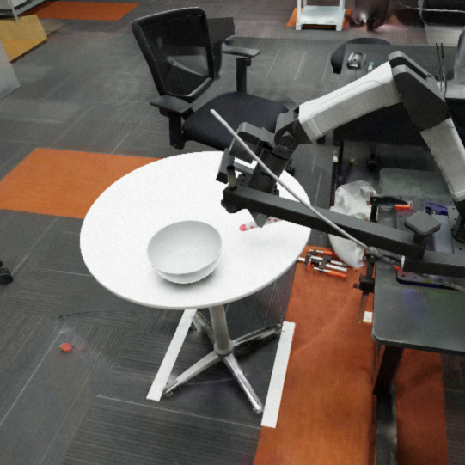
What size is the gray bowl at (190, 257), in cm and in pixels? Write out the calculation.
Actual size: about 17.2 cm
Edge pixels: (146, 251), (221, 251)
Size in the image = 221 - 146 = 75 px
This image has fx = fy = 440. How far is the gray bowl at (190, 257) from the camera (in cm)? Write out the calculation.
Depth = focal length * actual size / size in the image = 440 * 17.2 / 75 = 100.9 cm
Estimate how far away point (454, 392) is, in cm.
154.5
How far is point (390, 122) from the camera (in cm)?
168.3
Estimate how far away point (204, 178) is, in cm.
128.1
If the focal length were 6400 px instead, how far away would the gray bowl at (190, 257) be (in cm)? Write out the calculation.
Depth = focal length * actual size / size in the image = 6400 * 17.2 / 75 = 1467.7 cm
